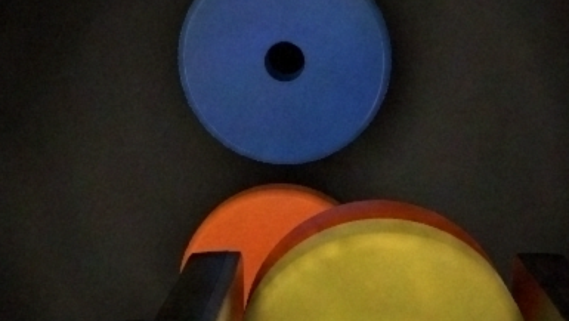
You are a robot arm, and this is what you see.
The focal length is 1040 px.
**In this picture, how far from the camera is the blue disc at column 352, row 59? In centimetres, please. Answer in a sentence.**
Seen from the camera, the blue disc at column 352, row 59 lies at a depth of 18.2 centimeters.

**Depth of point column 219, row 127 from the viewer? In centimetres, please. Answer in a sentence.**
From where the picture was taken, point column 219, row 127 is about 18.6 centimeters away.

**Please compute the straight-line distance between the blue disc at column 352, row 59 and point column 204, row 267. In centimetres, please. Answer in a sentence.**
The real-world distance between the blue disc at column 352, row 59 and point column 204, row 267 is approximately 6.1 centimeters.

**Tell me which of point column 204, row 267 and point column 116, row 314 is more distant from the lens. Answer in a sentence.**
Between point column 204, row 267 and point column 116, row 314, the one lying at greater depth is point column 116, row 314.

**Say whether point column 407, row 170 is located less than 9 centimeters from the camera that shot this. Yes or no?**
No.

**Say the depth of point column 513, row 145. In centimetres, please. Answer in a sentence.**
Point column 513, row 145 lies at roughly 19.5 centimeters from the camera.

**Work out how far point column 237, row 18 is from the camera's viewpoint. In centimetres, please. Answer in a sentence.**
Looking through the camera, point column 237, row 18 is about 18.1 centimeters away.

